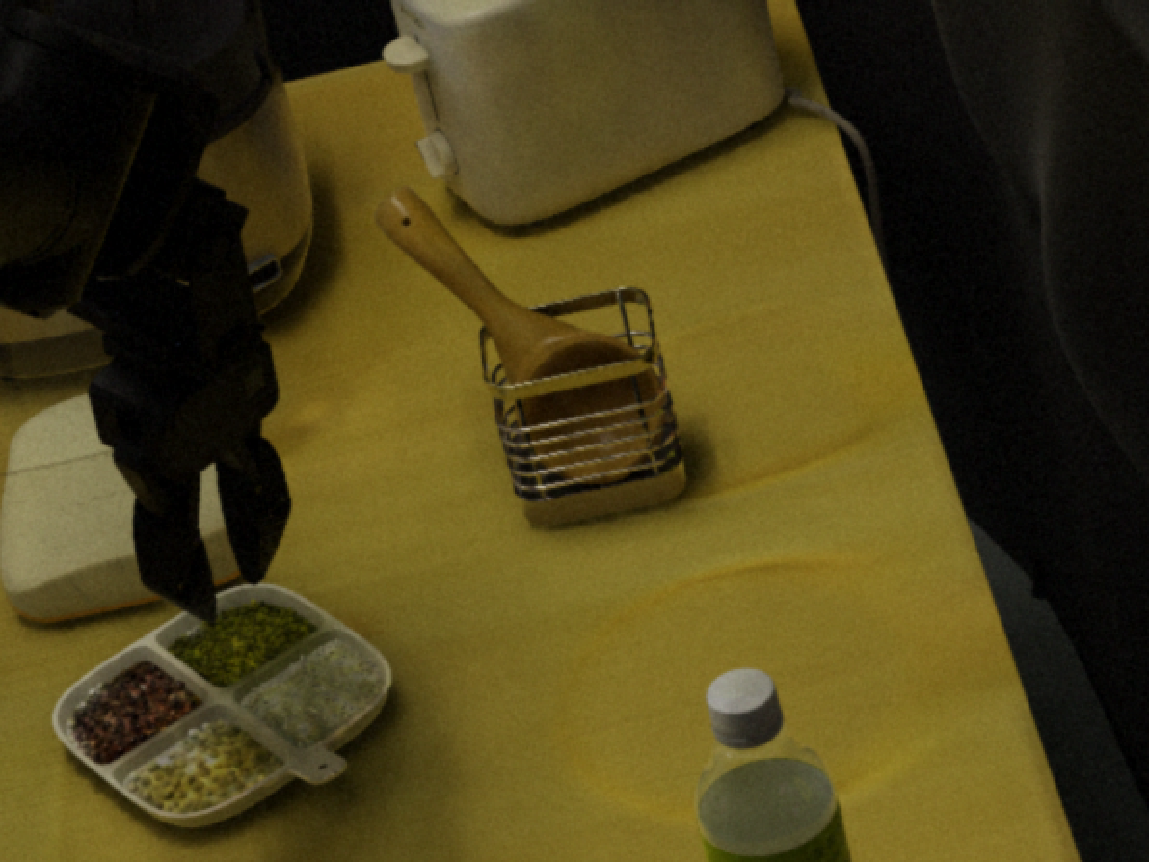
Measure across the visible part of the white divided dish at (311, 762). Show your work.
Physical size: about 16.0 cm
Edges: (114, 786), (356, 632)
Size in the image = sqrt((356 - 114)^2 + (786 - 632)^2) = 287 px
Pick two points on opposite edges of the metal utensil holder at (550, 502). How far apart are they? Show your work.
Physical size: about 9.8 cm
Edges: (499, 426), (668, 387)
Size in the image = sqrt((668 - 499)^2 + (426 - 387)^2) = 173 px
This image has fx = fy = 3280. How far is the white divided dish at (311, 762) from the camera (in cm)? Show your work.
Distance from the camera = focal length * physical size / size in the image = 3280 * 16.0 / 287 = 182.9 cm
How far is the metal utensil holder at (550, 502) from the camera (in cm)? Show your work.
Distance from the camera = focal length * physical size / size in the image = 3280 * 9.8 / 173 = 185.8 cm
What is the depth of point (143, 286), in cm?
161.8
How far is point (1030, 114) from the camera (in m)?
2.072
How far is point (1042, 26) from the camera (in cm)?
199.8
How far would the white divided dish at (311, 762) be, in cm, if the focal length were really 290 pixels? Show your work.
Distance from the camera = focal length * physical size / size in the image = 290 * 16.0 / 287 = 16.2 cm
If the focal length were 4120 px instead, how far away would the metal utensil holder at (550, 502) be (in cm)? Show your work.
Distance from the camera = focal length * physical size / size in the image = 4120 * 9.8 / 173 = 233.4 cm
